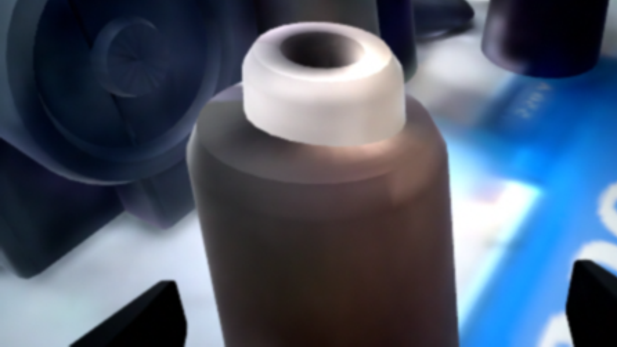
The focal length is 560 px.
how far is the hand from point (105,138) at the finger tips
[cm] approximately 12.4 cm
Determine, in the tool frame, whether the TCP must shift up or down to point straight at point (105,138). down
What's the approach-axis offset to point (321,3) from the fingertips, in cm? approximately 13.6 cm
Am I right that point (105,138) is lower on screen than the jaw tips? nope
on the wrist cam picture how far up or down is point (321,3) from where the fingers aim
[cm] up: 2.1 cm
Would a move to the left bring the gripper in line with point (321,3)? yep
